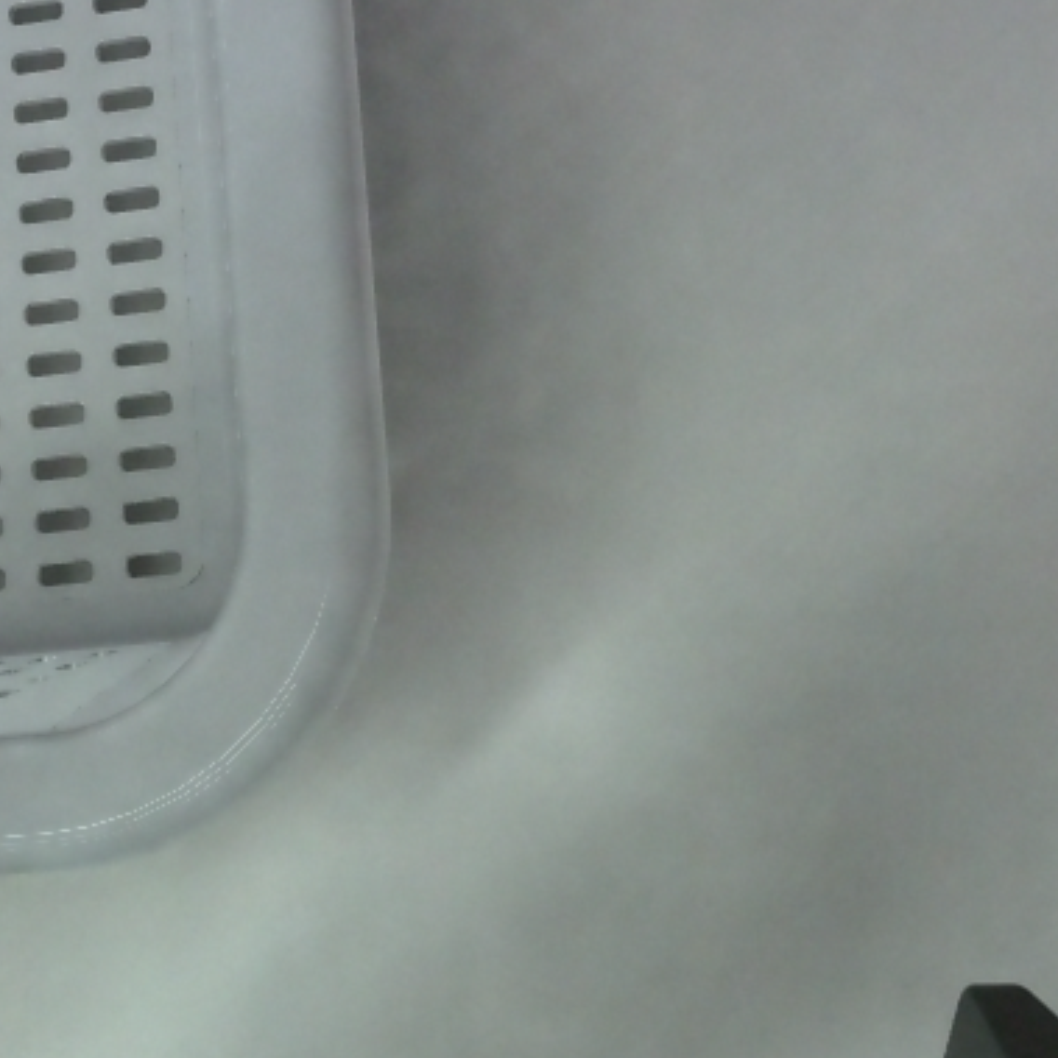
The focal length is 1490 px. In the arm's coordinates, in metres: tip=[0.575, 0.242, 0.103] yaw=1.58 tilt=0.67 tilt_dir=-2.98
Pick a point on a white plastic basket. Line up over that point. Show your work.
White plastic basket: at (15, 749)
Spot straight below the gripper: (509, 884)
Offset right in the image ~ -0.044 m
Offset up in the image ~ 0.021 m
Image right, in the arm's axes = (cos(yaw), sin(yaw)) = (cos(1.58), sin(1.58)) = (-0.009, 1.000)
Image up, in the arm's axes = (-sin(yaw), cos(yaw)) = (-1.000, -0.009)
Move = offset right * image right + offset up * image up = -0.044 * (-0.009, 1.000) + 0.021 * (-1.000, -0.009) = (-0.021, -0.044) m
Target = tip + move = (0.575, 0.242) + (-0.021, -0.044) = (0.554, 0.198) m
Distance to move = sqrt((-0.021)**2 + (-0.044)**2) = 0.049 m
Already lined up (within 0.02 m)? 0.049 >= 0.02, so no
